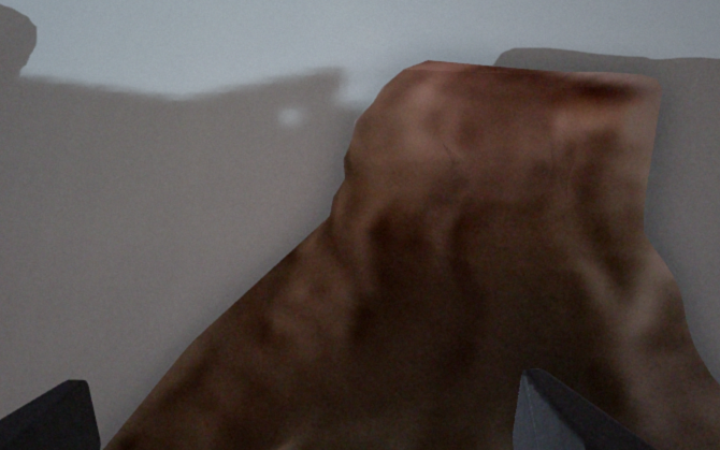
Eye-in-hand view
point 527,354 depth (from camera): 16.2 centimetres.
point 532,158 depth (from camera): 16.6 centimetres.
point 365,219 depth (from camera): 16.3 centimetres.
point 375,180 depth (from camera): 16.5 centimetres.
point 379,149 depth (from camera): 16.3 centimetres.
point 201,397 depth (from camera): 17.1 centimetres.
